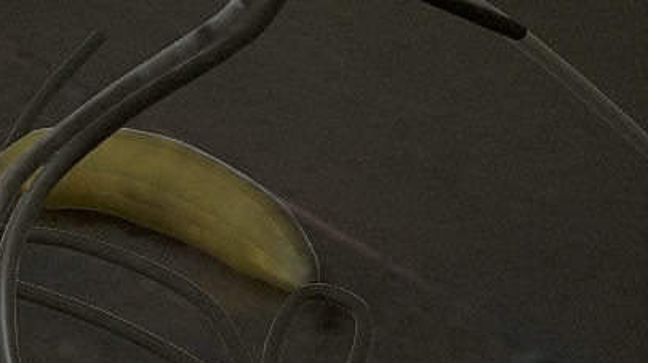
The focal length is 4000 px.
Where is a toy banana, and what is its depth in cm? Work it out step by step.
Pixel: (186, 175)
Opposite edges: (182, 239), (211, 155)
Span in the image = sqrt((211 - 182)^2 + (239 - 155)^2) = 89 px
Actual span: about 4.0 cm
Distance = focal length * actual span / span in the image = 4000 * 4.0 / 89 = 179.8 cm
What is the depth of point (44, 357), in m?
1.710
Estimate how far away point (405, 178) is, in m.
1.880
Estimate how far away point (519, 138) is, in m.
1.928
